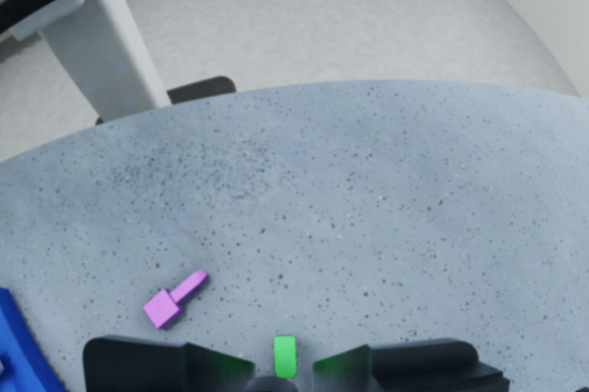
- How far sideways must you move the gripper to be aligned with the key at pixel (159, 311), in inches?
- That's 3.0 inches left.
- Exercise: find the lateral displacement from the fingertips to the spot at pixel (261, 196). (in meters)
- Roughly 0.017 meters left.
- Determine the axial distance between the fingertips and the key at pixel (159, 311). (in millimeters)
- The key at pixel (159, 311): 34 millimeters.
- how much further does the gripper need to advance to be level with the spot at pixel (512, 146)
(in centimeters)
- I'd say 6.8 centimeters.
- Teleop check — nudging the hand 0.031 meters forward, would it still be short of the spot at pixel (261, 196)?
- Yep.
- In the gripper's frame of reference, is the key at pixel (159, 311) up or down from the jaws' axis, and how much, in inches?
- It's 0.9 inches up in the gripper's frame.
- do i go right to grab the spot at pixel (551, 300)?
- Yep.
